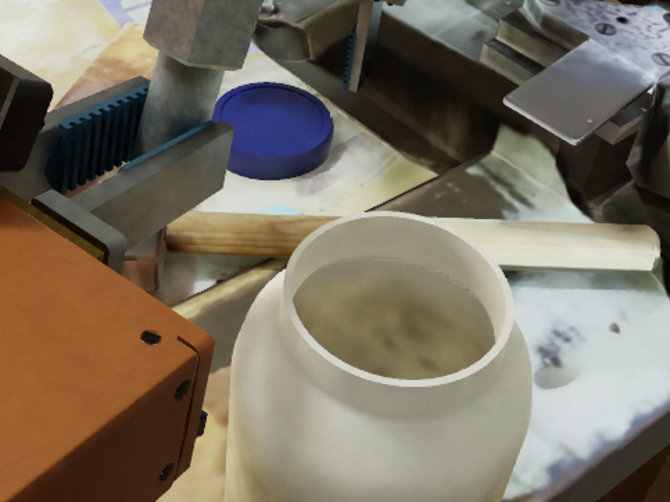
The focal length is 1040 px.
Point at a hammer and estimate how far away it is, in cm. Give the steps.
Location: (569, 248)
Endpoints: (543, 270), (545, 222)
Size in pixels = sqrt((545 - 543)^2 + (270 - 222)^2) = 48 px
True size ≈ 2.7 cm
Depth = focal length * true size / size in pixels = 1040 * 2.7 / 48 = 58.5 cm
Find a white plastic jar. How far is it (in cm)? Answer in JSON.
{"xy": [427, 348], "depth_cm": 42.5}
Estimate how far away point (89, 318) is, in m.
0.221
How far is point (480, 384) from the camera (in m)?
0.324
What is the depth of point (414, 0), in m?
0.697
